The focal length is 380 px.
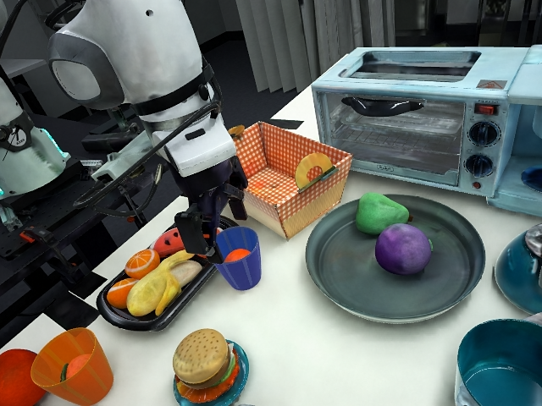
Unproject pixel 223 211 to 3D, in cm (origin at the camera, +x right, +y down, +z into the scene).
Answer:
(-9.5, 1.7, 77.8)

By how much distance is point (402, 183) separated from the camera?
0.724 metres

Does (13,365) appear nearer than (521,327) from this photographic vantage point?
No

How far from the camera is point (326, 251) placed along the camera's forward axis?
617 mm

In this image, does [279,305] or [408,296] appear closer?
[408,296]

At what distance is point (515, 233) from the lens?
57.3 centimetres

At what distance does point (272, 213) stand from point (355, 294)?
181 mm

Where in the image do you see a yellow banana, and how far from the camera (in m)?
(163, 293), 0.568 m

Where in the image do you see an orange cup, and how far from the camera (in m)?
(97,376), 0.479 m

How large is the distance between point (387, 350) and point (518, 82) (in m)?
0.402

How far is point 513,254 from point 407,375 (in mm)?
203

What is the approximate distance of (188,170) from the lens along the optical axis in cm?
38.9

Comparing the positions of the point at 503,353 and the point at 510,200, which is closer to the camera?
the point at 503,353

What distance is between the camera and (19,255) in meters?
0.741

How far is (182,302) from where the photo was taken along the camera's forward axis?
1.874 ft

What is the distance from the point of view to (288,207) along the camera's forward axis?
60.9 cm

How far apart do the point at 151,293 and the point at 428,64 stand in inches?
24.36

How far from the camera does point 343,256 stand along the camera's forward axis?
23.69 inches

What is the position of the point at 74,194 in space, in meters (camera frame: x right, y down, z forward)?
(-0.436, -0.020, 0.863)

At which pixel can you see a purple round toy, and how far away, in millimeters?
(407,249), 508 millimeters
